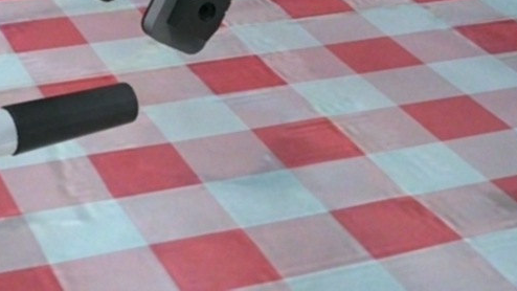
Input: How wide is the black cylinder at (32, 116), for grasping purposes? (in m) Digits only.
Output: 0.015
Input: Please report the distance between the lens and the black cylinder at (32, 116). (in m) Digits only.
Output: 0.444
